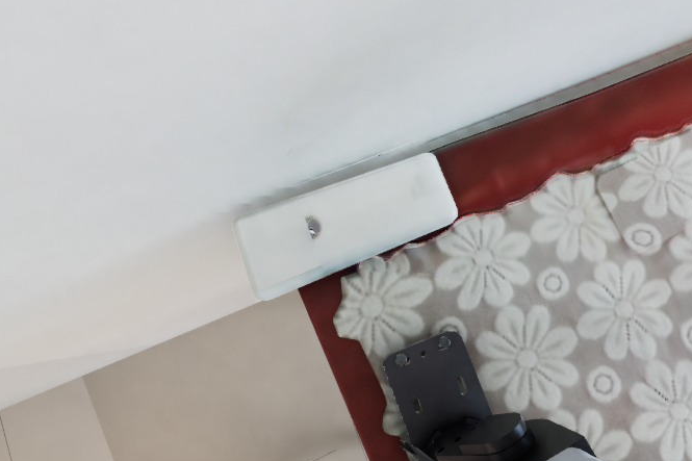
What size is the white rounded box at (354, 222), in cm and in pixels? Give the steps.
True span ≈ 18.7 cm
Opposite edges: (242, 261), (449, 191)
Span in pixels = √((449 − 242)² + (261 − 191)²) = 219 px
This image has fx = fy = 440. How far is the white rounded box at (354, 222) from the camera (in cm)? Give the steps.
Depth = focal length × true span / span in pixels = 440 × 18.7 / 219 = 37.6 cm
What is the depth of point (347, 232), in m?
0.376
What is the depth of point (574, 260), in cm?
40.9
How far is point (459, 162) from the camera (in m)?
0.420
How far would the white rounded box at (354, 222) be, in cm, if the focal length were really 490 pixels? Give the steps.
Depth = focal length × true span / span in pixels = 490 × 18.7 / 219 = 41.8 cm
